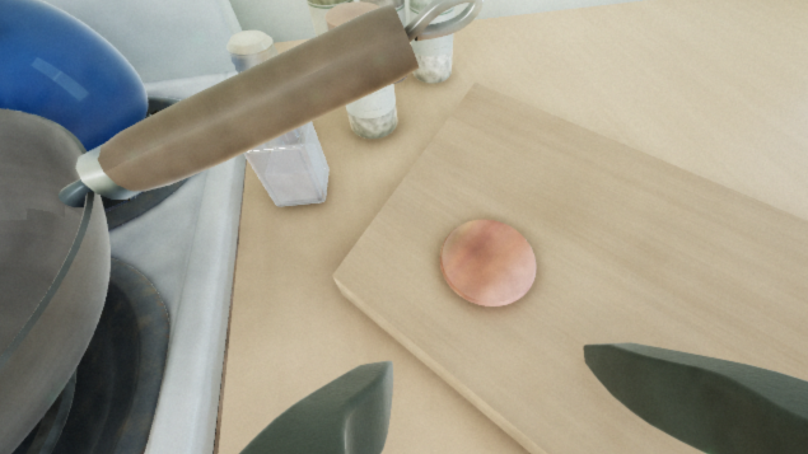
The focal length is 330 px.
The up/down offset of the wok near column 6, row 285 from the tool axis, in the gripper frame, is 21 mm up.
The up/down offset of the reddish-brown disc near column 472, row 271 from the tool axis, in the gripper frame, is 30 mm up.
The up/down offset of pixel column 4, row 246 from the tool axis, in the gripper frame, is 45 mm up.
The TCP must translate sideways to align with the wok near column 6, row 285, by 292 mm left.
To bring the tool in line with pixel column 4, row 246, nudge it left.
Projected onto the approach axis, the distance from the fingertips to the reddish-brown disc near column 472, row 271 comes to 67 mm.
